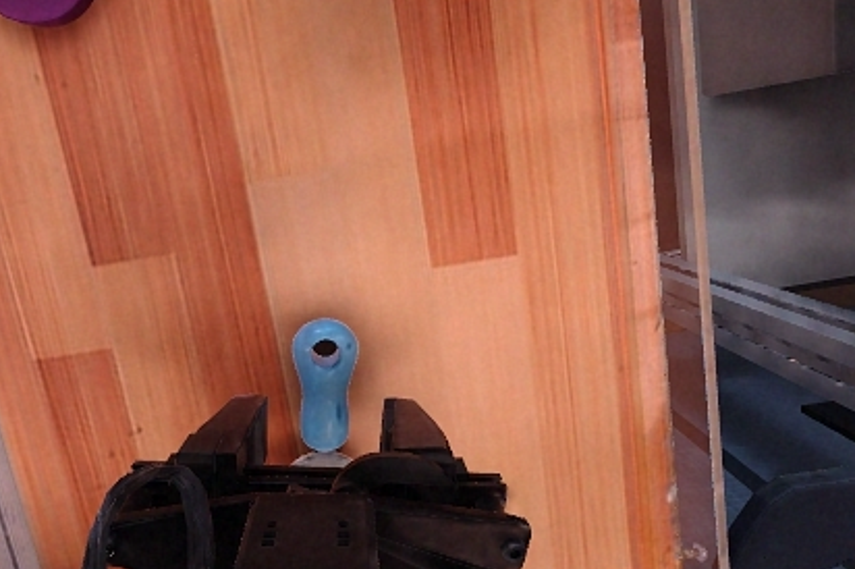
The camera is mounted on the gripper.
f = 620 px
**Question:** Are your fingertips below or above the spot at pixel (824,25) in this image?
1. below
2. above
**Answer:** 1

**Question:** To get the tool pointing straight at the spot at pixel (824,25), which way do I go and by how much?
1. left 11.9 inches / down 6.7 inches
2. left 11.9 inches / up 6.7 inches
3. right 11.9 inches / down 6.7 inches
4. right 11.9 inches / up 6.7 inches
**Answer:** 4

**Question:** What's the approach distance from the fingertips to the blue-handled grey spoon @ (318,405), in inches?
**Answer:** 0.3 inches

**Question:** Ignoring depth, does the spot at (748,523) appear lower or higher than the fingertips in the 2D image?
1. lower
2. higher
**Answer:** 1

